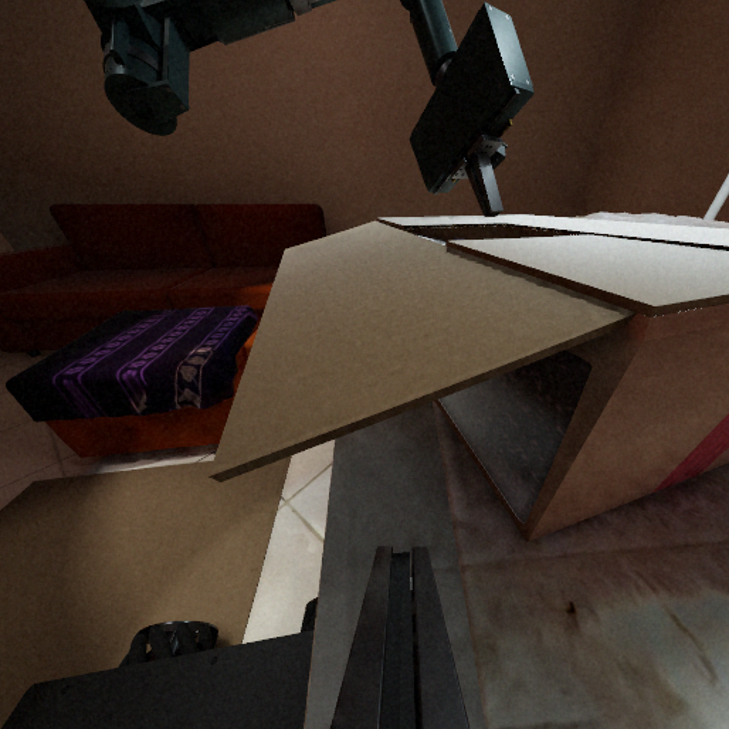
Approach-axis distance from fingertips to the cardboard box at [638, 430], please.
Roughly 3.5 centimetres ahead of the tips.
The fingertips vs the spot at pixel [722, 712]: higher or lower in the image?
The fingertips are higher in the image.
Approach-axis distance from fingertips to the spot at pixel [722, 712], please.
Roughly 2.7 centimetres ahead of the tips.
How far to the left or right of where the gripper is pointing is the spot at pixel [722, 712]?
11.6 centimetres to the right.
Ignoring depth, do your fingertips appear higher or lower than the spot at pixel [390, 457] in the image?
In the image, the fingertips appear lower than the spot at pixel [390, 457].
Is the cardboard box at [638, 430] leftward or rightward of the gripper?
Confirmed: right.
